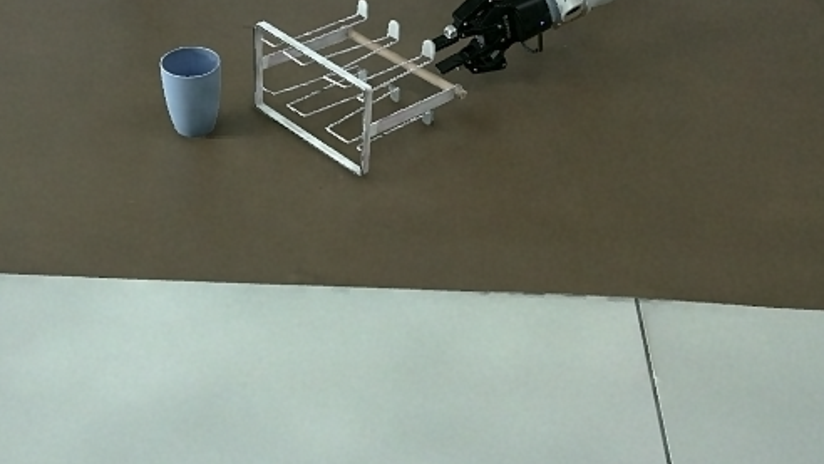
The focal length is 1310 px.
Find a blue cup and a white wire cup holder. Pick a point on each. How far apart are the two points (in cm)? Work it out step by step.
Blue cup: pixel (193, 82), depth: about 170.5 cm
White wire cup holder: pixel (268, 61), depth: about 181.6 cm
Difference in the image plane: about 9.0 cm
Depth difference = 181.6 - 170.5 = 11.1 cm
Distance = sqrt(difference in the image plane^2 + depth difference^2) = sqrt(9.0^2 + 11.1^2) = 14.3 cm
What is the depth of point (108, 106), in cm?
182.0
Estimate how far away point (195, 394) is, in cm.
138.7
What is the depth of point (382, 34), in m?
2.022
